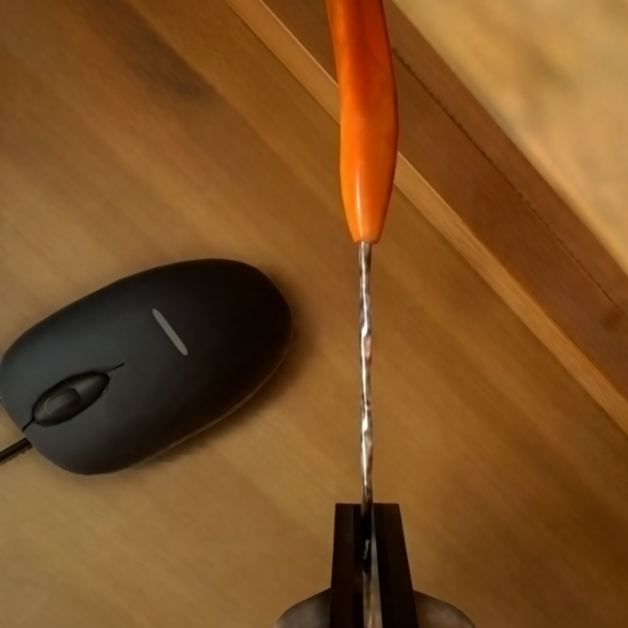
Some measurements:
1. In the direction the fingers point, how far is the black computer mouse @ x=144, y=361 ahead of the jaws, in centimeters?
4.1 cm
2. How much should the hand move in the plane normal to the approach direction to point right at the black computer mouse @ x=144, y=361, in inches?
left: 2.9 in, up: 1.3 in
